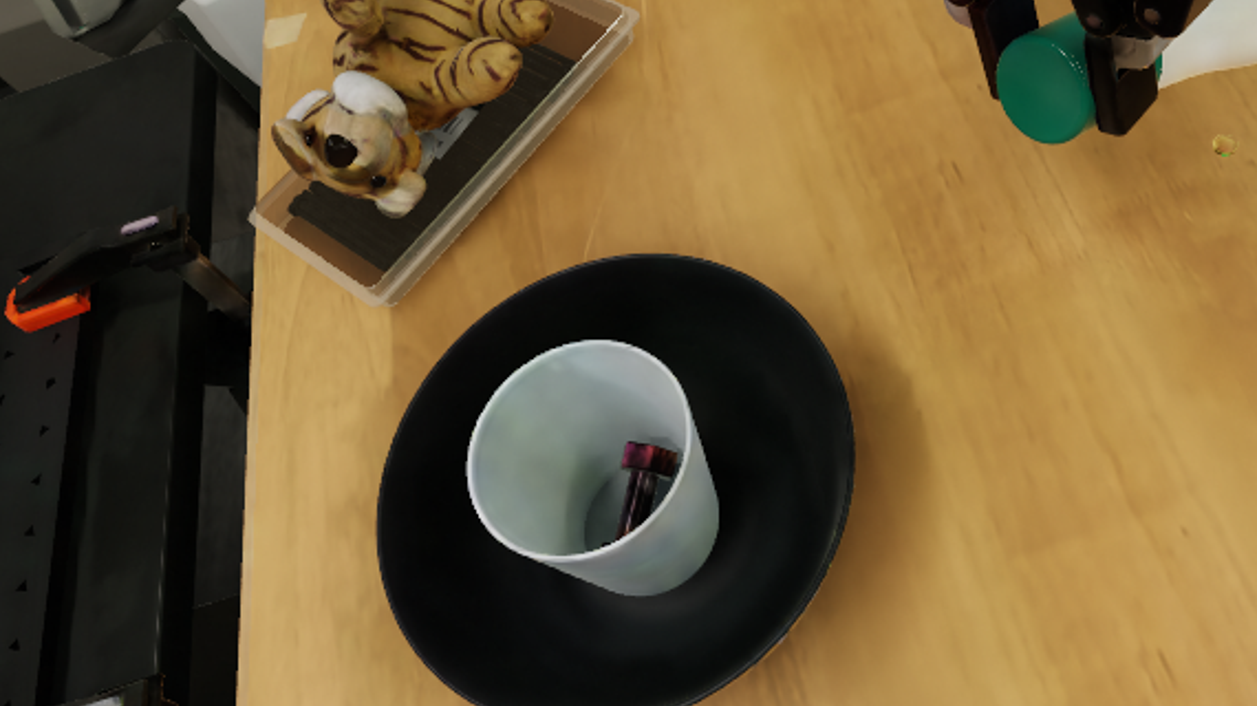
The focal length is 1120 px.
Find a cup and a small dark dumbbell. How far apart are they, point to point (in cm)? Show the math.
Cup: pixel (543, 448), depth ≈ 41.1 cm
Small dark dumbbell: pixel (636, 497), depth ≈ 41.7 cm
Difference across the image ≈ 3.8 cm
Depth difference = 41.7 - 41.1 = 0.6 cm
Total distance = sqrt(difference across the image^2 + depth difference^2) = sqrt(3.8^2 + 0.6^2) = 3.8 cm
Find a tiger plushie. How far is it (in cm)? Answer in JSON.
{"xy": [411, 73], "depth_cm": 51.1}
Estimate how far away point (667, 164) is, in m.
0.54
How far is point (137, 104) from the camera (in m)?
0.65
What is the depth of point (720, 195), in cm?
51.9
